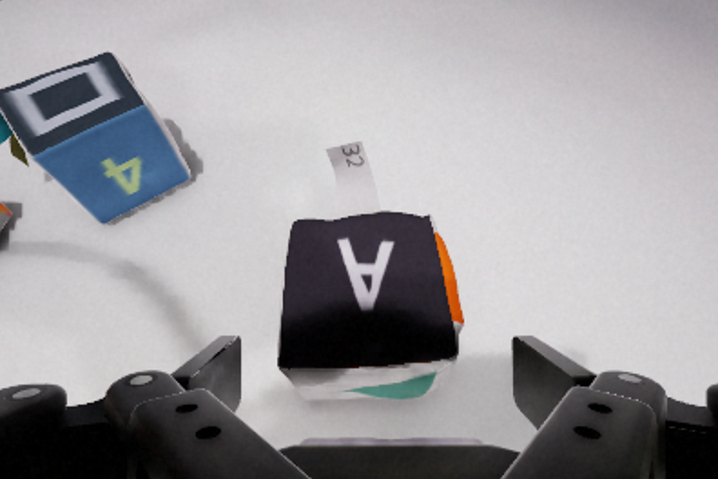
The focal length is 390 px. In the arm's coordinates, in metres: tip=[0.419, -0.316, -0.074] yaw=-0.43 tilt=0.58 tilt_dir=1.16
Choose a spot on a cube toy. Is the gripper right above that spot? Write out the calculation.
Cube toy: pixel (363, 325)
Going straight down, the gripper lands at: (373, 367)
Offset right in the image ~ -0.004 m
Offset up in the image ~ 0.017 m
Image right, in the arm's axes = (cos(yaw), sin(yaw)) = (cos(-0.43), sin(-0.43)) = (0.909, -0.417)
Image up, in the arm's axes = (-sin(yaw), cos(yaw)) = (0.417, 0.909)
Move = offset right * image right + offset up * image up = -0.004 * (0.909, -0.417) + 0.017 * (0.417, 0.909) = (0.003, 0.017) m
New position = tip + move = (0.419, -0.316) + (0.003, 0.017) = (0.422, -0.299) m
Distance to move = sqrt(0.003**2 + 0.017**2) = 0.017 m
Lined up (within 0.02 m)? 0.017 < 0.02, so yes
